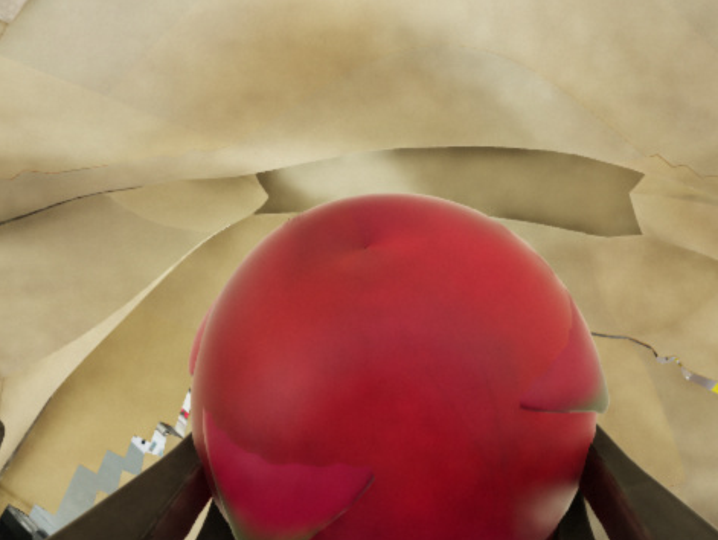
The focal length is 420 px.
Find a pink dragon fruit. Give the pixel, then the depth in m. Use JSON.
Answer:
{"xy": [464, 441], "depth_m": 0.052}

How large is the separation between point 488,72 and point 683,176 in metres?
0.097

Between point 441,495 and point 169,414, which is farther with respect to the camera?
point 169,414

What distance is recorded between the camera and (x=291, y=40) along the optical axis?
0.125 meters

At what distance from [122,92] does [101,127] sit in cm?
1.4

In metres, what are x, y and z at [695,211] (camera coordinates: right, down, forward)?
(0.116, -0.020, 0.111)

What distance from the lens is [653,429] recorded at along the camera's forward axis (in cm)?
11.2

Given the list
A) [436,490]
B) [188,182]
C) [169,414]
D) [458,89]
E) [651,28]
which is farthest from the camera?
[188,182]

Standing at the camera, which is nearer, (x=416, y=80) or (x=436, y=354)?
(x=436, y=354)

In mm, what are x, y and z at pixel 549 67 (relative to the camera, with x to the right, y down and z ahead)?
(72, -78, 136)

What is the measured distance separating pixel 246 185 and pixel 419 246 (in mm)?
224

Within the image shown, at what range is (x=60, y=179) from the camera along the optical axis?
118 mm

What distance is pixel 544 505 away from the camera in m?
0.059

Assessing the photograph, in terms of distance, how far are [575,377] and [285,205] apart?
269 millimetres

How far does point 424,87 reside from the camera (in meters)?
0.193

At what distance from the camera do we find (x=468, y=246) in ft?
0.212

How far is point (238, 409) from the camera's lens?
0.193 feet

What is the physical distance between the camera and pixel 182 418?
1.178 feet
